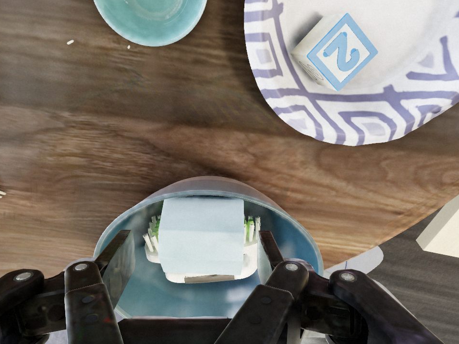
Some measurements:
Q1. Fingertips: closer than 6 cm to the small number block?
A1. nope

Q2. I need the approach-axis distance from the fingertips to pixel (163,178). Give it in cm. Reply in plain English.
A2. Pixel (163,178) is 10.3 cm ahead.

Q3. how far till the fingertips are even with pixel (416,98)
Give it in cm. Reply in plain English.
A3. About 4.4 cm.

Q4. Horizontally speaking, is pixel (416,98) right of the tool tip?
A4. yep

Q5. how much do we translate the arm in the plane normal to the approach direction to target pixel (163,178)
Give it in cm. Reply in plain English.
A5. About 3.5 cm to the left and 1.6 cm up.

